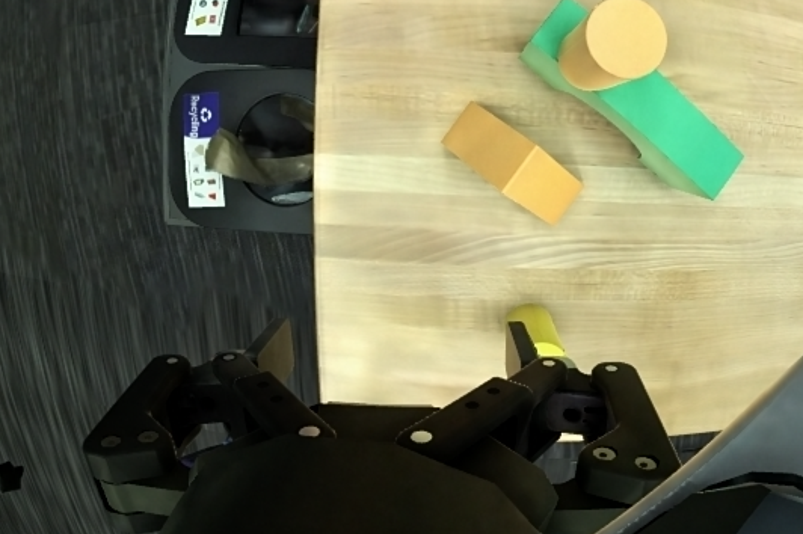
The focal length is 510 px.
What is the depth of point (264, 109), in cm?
101.9
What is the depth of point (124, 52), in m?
1.35
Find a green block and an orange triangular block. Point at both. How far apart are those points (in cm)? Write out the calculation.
Green block: at (690, 150), depth: about 28.5 cm
Orange triangular block: at (529, 181), depth: about 32.5 cm
Offset in the image plane: about 9.7 cm
Depth offset = 32.5 - 28.5 = 4.0 cm
Total distance = sqrt(offset in the image plane^2 + depth offset^2) = sqrt(9.7^2 + 4.0^2) = 10.5 cm
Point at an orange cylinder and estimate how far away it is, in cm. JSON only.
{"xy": [610, 39], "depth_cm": 20.6}
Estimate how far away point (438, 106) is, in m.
0.36
